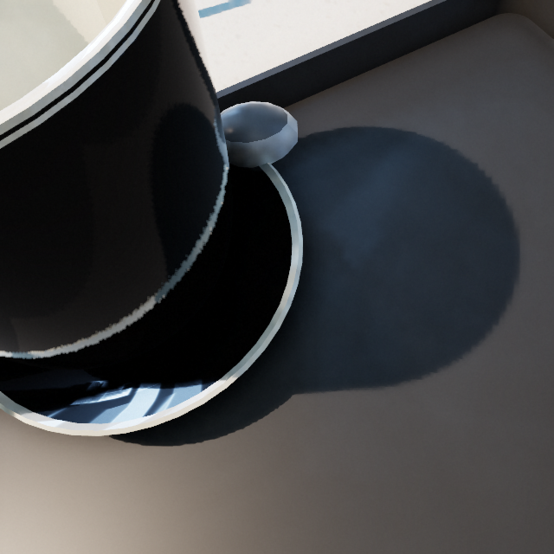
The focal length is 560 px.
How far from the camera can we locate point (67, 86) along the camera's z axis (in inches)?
2.72

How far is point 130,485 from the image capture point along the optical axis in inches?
5.70

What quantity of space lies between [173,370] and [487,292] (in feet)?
0.294

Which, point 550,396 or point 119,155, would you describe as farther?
point 550,396

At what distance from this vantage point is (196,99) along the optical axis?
3.84 inches

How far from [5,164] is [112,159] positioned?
0.62 inches

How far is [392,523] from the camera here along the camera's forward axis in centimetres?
13.3

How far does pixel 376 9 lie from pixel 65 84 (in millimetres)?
196

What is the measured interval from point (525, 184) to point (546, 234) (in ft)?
0.061

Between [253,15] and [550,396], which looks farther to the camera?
[253,15]

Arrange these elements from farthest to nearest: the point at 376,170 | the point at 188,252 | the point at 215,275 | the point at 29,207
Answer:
the point at 376,170
the point at 215,275
the point at 188,252
the point at 29,207

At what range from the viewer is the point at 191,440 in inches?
5.85

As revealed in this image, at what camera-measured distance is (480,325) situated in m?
0.154

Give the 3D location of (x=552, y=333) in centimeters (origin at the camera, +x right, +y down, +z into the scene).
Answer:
(7.3, 1.5, 15.0)

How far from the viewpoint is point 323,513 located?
0.136 metres

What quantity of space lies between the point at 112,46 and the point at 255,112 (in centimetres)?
9.2

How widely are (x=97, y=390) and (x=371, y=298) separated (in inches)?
3.12

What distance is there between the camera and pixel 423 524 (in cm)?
13.2

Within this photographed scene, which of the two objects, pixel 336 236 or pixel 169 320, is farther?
pixel 336 236

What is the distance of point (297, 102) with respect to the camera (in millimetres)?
202

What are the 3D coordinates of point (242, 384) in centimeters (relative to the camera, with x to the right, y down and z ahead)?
(-0.9, 2.9, 15.4)

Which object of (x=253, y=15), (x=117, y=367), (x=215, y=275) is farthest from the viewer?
(x=253, y=15)

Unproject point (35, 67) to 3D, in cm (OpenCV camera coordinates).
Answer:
(-6.3, -5.4, 14.7)
